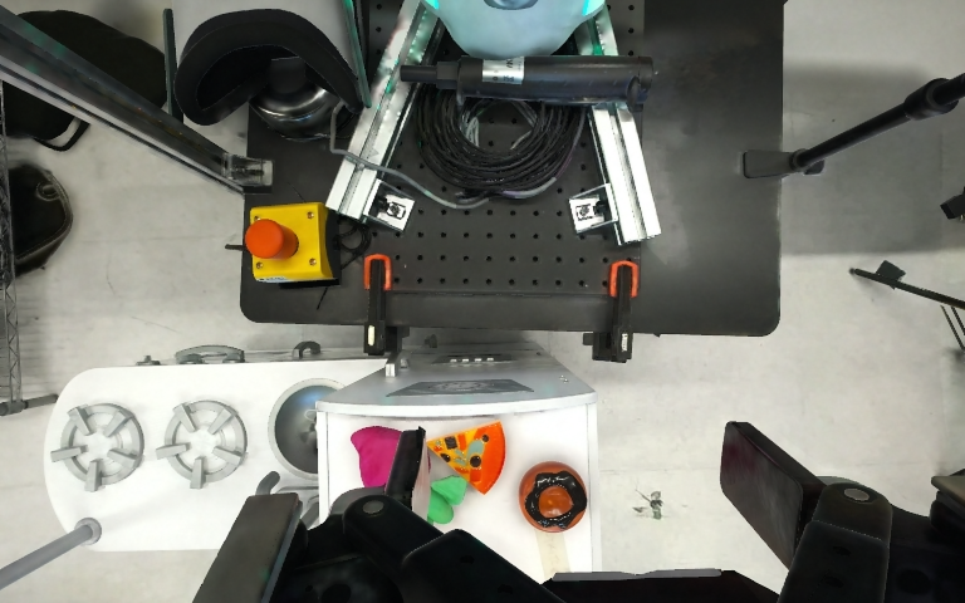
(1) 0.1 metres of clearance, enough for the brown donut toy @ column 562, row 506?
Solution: Yep.
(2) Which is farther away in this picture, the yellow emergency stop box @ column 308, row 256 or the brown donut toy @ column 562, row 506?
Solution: yellow emergency stop box
